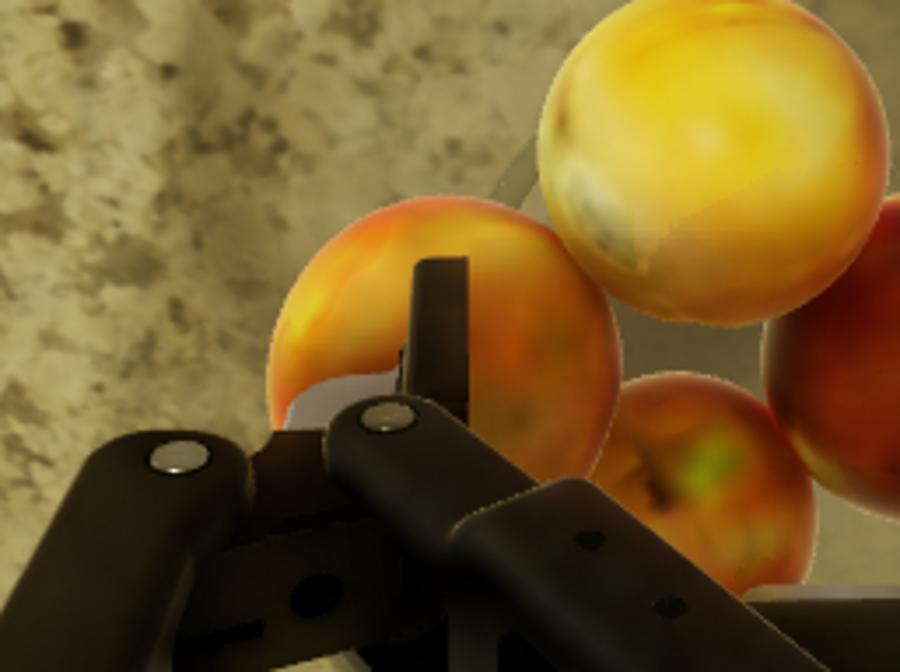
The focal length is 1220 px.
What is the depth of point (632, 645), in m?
0.079
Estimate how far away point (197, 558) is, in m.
0.098
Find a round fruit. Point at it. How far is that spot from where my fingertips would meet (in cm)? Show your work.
Where the fingertips would meet: pixel (750, 294), depth ≈ 16.9 cm
Round fruit: pixel (733, 103), depth ≈ 18.7 cm
Ahead = object depth − fingertip depth = 18.7 − 16.9 = 1.8 cm
Right of the fingertips ≈ 0.1 cm
Down from the fingertips ≈ -2.8 cm
Total distance = √(ahead² + right² + down²) = √(1.8² + 0.1² + (-2.8)²) = 3.3 cm
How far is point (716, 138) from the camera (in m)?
0.187
